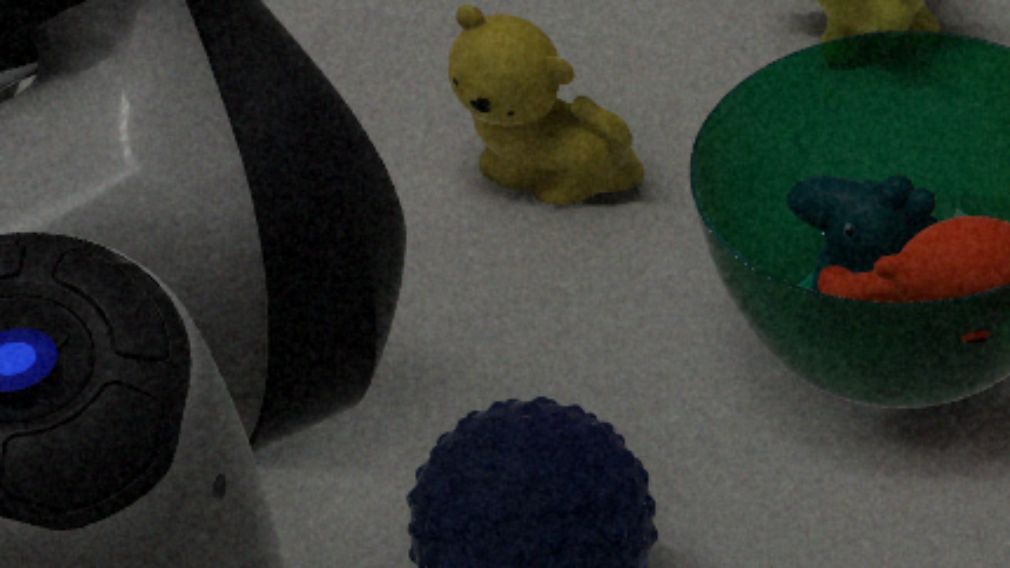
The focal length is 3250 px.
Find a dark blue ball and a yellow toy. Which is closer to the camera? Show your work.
Dark blue ball: pixel (499, 529), depth ≈ 107.2 cm
Yellow toy: pixel (557, 132), depth ≈ 126.9 cm
Depths: 107.2 < 126.9
Answer: dark blue ball
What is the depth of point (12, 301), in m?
0.63
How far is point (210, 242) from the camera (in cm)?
71.1
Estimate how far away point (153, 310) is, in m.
0.63
